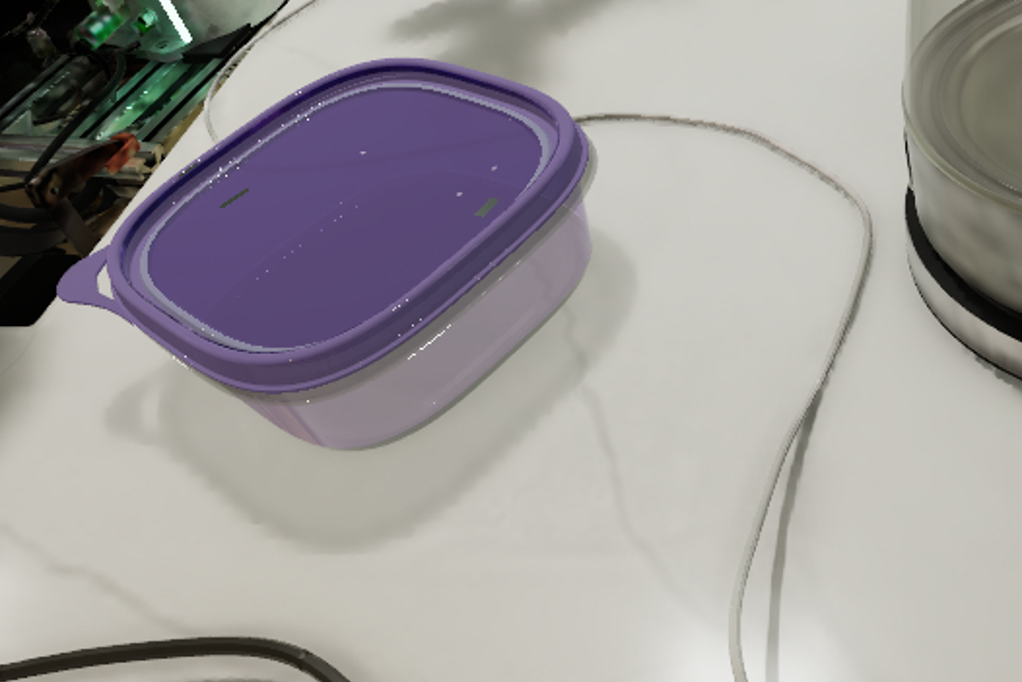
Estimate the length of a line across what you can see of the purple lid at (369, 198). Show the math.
Real size ~ 16.7 cm
Endpoints: (168, 349), (522, 84)
Size in the image = sqrt((522 - 168)**2 + (349 - 84)**2) = 442 px
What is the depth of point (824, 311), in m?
0.39
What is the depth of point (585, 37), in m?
0.58
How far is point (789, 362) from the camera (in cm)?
38.1
